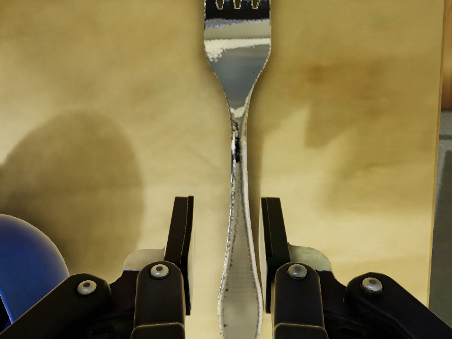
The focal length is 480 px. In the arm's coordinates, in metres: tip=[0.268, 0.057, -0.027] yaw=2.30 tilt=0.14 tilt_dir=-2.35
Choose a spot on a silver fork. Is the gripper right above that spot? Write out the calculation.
Silver fork: at (239, 294)
Spot straight below the gripper: (228, 178)
Gap right in the picture ≈ 0.005 m
Gap up in the picture ≈ -0.058 m
Picture right, in the arm's axes = (cos(yaw), sin(yaw)) = (cos(2.30), sin(2.30)) = (-0.666, 0.746)
Picture up, in the arm's axes = (-sin(yaw), cos(yaw)) = (-0.746, -0.666)
Move = gap right × picture right + gap up × picture up = 0.005 × (-0.666, 0.746) + (-0.058) × (-0.746, -0.666) = (0.040, 0.042) m
Goal = tip + move = (0.268, 0.057) + (0.040, 0.042) = (0.308, 0.099) m
Length of the move = √(0.040² + 0.042²) = 0.058 m
Lined up (within 0.02 m)? 0.058 ≥ 0.02, so no
